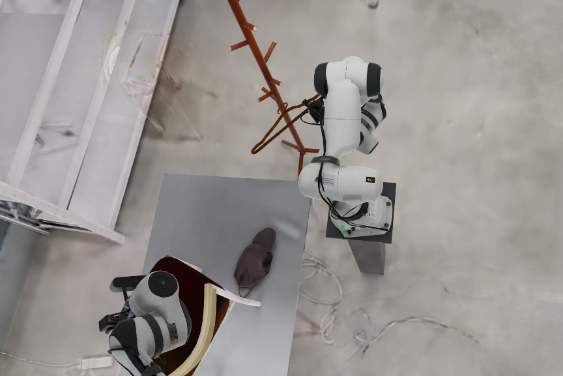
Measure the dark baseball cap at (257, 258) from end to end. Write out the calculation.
Actual size ~ 26.6 cm
Edge pixels: (237, 284), (275, 237)
Apparent size = sqrt((275 - 237)**2 + (284 - 237)**2) = 60 px
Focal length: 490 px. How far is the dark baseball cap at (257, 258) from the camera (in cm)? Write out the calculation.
Depth = focal length * actual size / apparent size = 490 * 26.6 / 60 = 217.2 cm
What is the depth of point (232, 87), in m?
3.417
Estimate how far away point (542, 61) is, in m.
2.986
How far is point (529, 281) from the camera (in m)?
2.623
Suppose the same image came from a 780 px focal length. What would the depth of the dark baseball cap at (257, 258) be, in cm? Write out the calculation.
Depth = focal length * actual size / apparent size = 780 * 26.6 / 60 = 345.8 cm
